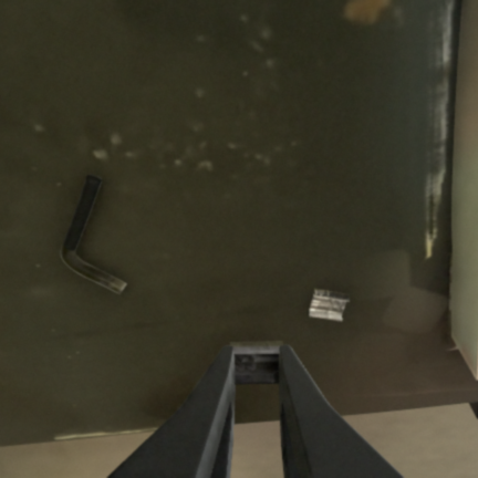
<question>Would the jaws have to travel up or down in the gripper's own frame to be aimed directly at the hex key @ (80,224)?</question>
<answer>It's up in the gripper's frame.</answer>
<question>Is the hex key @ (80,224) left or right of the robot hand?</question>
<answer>Left, that's it.</answer>
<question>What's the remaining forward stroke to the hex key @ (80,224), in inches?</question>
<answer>I'd say 2.0 inches.</answer>
